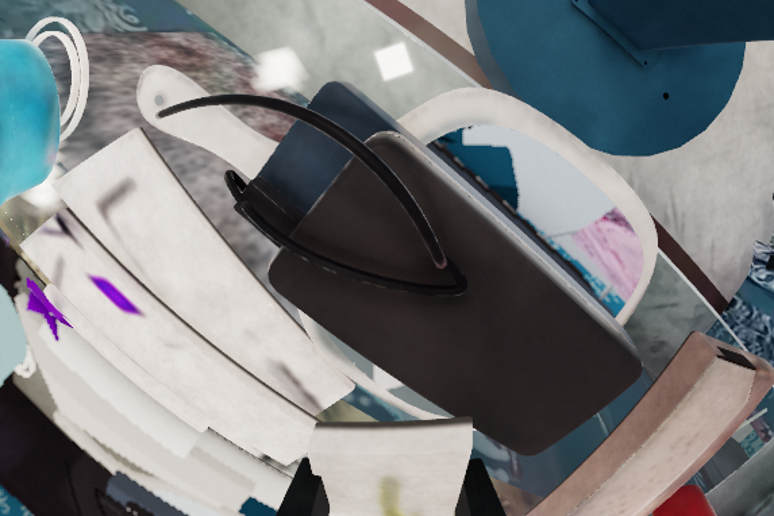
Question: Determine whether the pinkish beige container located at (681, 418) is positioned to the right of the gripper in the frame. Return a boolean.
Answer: true

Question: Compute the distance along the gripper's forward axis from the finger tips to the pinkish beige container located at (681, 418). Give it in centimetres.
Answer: 5.1

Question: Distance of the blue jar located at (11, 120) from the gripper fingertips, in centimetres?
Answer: 22.3

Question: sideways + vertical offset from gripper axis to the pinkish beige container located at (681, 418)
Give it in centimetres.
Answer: right: 15.2, then down: 2.6

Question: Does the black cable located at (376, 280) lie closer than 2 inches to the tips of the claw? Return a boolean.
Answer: false

